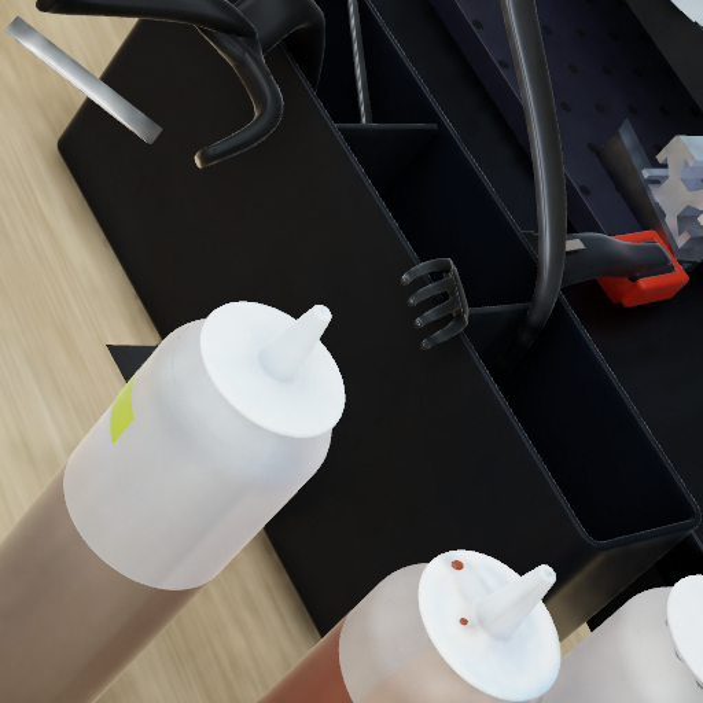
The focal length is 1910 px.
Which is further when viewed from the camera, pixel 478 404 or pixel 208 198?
pixel 208 198

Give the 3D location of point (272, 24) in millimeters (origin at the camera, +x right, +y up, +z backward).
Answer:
(-24, 100, -580)

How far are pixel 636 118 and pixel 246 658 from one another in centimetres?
42.9

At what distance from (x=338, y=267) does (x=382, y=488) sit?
70 millimetres

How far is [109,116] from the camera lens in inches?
26.28

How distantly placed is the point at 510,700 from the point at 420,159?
257 millimetres

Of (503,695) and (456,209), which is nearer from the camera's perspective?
(503,695)

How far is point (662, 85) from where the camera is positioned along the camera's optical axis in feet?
3.161

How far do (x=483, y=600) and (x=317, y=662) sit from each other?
0.146 feet

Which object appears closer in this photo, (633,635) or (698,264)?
(633,635)

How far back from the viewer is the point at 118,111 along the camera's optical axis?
551mm

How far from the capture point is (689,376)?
2.736 feet

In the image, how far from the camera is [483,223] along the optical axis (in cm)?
62.2

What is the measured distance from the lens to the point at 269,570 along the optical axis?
622mm

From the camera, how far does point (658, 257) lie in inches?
32.89

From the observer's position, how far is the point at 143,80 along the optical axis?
65.3cm

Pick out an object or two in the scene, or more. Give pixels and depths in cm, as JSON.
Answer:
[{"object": "dark utensil", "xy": [537, 94], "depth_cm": 58.9}, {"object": "squeeze bottle", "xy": [74, 573], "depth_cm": 47.0}, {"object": "black utensil", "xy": [452, 284], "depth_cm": 55.3}]

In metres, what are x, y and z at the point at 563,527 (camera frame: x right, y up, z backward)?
(0.060, -0.050, -0.539)
